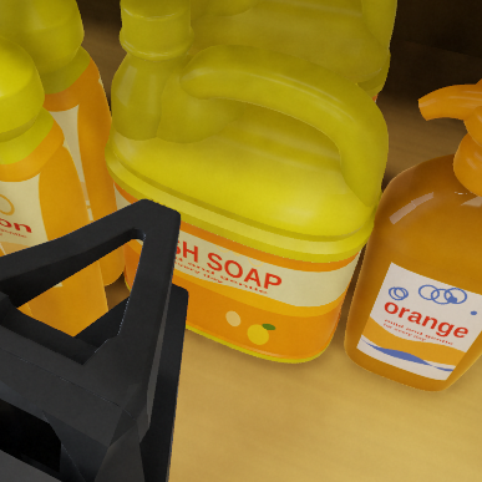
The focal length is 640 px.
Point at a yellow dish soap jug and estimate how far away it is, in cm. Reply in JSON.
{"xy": [255, 168], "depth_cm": 30.3}
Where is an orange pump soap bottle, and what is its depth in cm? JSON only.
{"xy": [451, 307], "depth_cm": 32.7}
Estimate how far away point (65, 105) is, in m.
0.31
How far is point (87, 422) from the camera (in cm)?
14.3
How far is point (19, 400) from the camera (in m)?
0.16
